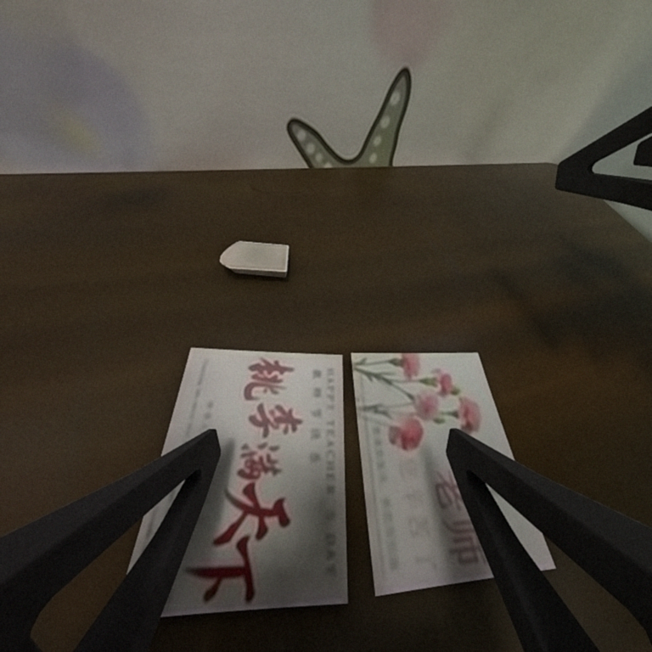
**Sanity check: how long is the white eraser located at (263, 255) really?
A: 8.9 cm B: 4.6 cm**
B

